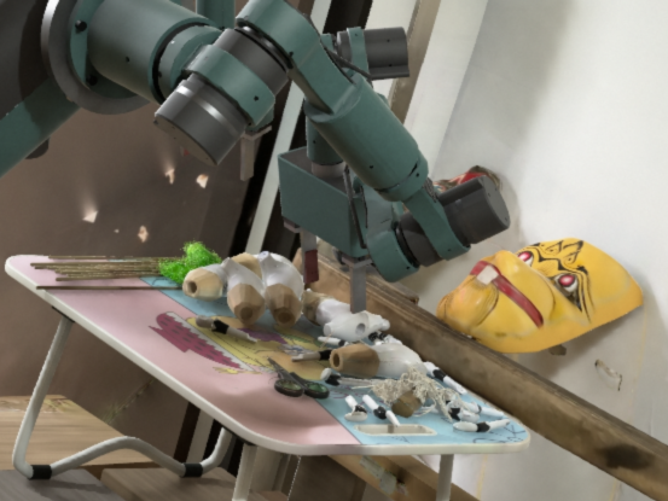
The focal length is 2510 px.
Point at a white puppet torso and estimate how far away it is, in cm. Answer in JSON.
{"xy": [367, 367], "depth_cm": 284.6}
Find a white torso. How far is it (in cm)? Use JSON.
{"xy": [280, 306], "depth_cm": 296.5}
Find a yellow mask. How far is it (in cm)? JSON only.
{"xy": [510, 301], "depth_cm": 295.1}
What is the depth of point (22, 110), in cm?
247.5
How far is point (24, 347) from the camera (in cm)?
355.3
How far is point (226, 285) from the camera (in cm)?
303.0
